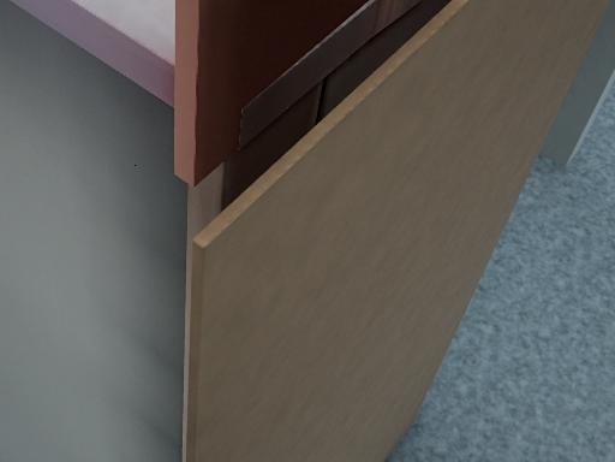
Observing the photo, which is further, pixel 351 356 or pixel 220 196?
pixel 351 356

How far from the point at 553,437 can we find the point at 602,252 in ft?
0.887

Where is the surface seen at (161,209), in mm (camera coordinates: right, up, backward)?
(-50, 7, -333)

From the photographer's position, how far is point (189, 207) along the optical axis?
1.013 ft

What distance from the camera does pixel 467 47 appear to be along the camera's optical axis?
0.367 m

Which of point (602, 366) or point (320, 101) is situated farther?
point (602, 366)

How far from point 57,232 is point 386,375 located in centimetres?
32.7

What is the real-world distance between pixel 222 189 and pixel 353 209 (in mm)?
84

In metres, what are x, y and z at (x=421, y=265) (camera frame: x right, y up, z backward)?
(0.064, -0.019, -0.543)

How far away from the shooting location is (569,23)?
50.6cm

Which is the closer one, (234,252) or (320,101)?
(234,252)

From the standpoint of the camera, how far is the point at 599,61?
113.5 centimetres

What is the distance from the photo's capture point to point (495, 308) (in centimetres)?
113.0

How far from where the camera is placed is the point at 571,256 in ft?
3.897

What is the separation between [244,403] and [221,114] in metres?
0.167

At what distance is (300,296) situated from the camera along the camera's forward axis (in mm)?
369

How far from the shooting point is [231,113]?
0.854ft
